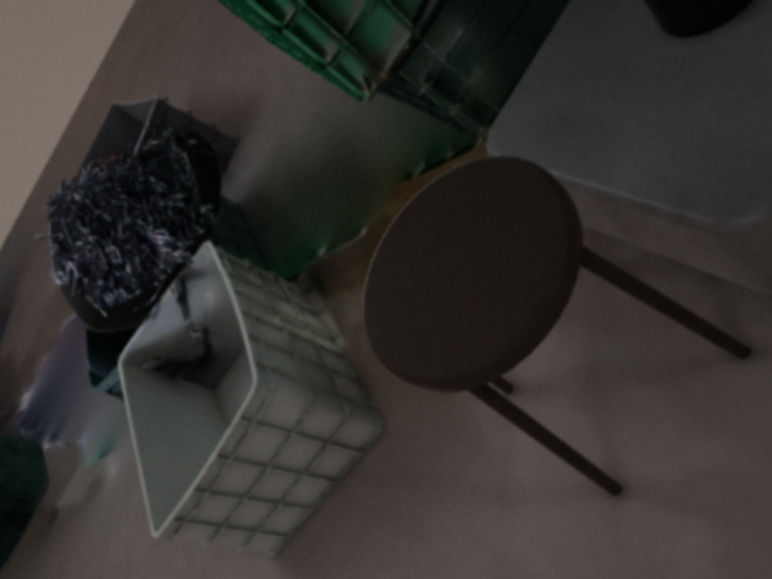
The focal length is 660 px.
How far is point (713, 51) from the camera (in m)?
0.82
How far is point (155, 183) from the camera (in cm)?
163.6
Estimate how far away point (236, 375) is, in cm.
184.2
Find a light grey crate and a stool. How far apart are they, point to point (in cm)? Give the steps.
Light grey crate: pixel (263, 378), depth ≈ 122.9 cm
Stool: pixel (473, 232), depth ≈ 78.4 cm
Offset across the image ≈ 34.5 cm
Depth offset = 122.9 - 78.4 = 44.5 cm
Straight-line distance = sqrt(offset across the image^2 + depth offset^2) = sqrt(34.5^2 + 44.5^2) = 56.3 cm
